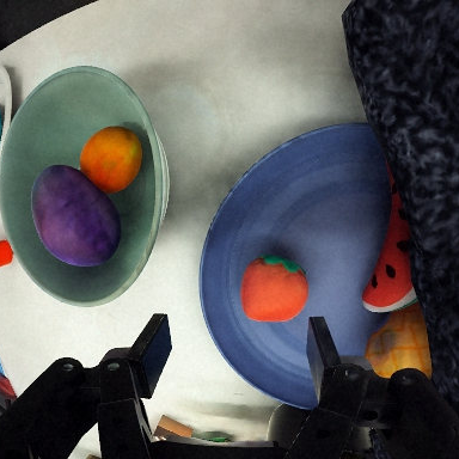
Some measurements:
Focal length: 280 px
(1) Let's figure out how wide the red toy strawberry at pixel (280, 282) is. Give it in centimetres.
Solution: 4.7 cm
